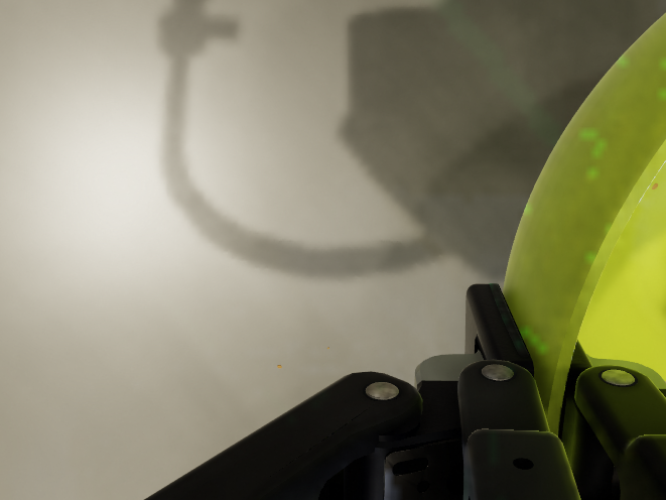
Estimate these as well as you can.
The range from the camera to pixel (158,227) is 25.8 cm.
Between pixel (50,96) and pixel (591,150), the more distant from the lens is pixel (50,96).
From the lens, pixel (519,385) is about 12.4 cm away.
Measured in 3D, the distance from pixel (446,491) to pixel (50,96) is 17.9 cm.
